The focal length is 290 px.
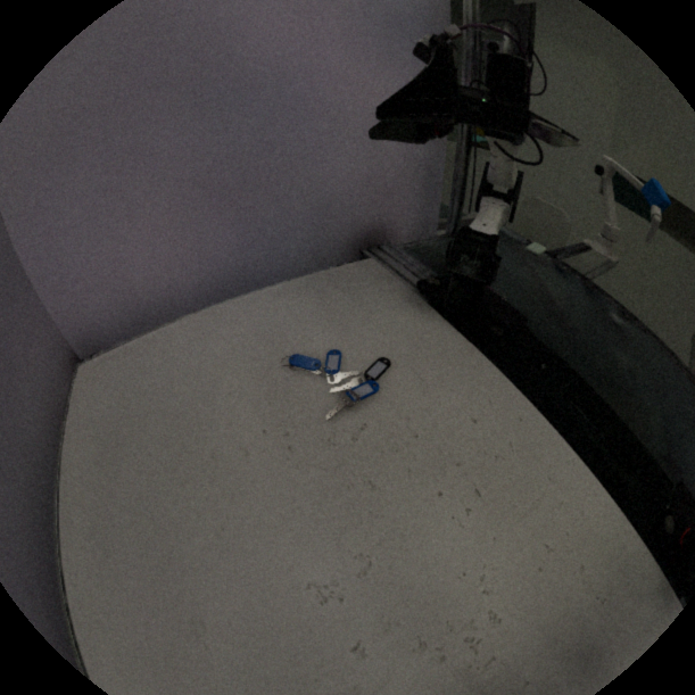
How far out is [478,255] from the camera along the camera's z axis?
0.378 metres

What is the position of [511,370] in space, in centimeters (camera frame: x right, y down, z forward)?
(25.3, 3.4, 39.7)

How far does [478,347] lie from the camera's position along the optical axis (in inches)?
17.02

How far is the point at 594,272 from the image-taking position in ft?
2.139

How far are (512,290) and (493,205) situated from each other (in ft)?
0.625

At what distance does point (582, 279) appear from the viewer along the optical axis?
2.010ft

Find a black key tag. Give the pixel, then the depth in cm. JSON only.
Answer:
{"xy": [377, 369], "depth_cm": 40.4}

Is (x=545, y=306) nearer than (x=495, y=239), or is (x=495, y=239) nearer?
(x=495, y=239)

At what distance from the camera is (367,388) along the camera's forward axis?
0.378 metres

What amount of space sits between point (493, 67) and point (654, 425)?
616mm

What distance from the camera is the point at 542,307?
1.682 ft

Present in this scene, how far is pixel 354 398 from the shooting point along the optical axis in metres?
0.366

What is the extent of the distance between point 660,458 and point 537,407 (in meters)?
0.278

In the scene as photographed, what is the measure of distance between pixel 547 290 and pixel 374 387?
508 millimetres

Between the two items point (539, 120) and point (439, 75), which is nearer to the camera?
point (439, 75)

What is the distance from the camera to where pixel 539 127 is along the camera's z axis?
40.3 cm

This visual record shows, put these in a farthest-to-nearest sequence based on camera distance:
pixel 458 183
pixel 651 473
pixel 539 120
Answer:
pixel 458 183 → pixel 539 120 → pixel 651 473

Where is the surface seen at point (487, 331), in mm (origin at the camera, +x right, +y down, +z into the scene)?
(231, -27, 440)
